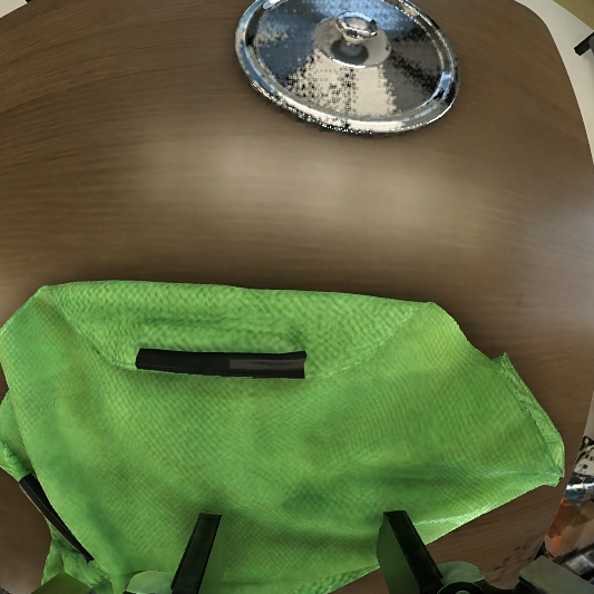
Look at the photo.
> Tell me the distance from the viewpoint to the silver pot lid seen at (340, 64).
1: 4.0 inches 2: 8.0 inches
1
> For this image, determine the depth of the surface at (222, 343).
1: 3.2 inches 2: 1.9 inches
1
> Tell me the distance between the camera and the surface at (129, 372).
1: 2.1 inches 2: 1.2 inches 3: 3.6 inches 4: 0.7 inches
3
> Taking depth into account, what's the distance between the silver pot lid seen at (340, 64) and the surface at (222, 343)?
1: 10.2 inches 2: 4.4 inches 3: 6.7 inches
2
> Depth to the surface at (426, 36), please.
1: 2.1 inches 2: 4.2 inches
2
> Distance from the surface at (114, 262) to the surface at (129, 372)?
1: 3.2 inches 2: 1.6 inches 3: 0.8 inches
2
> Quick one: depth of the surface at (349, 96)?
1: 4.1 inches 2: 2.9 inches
1
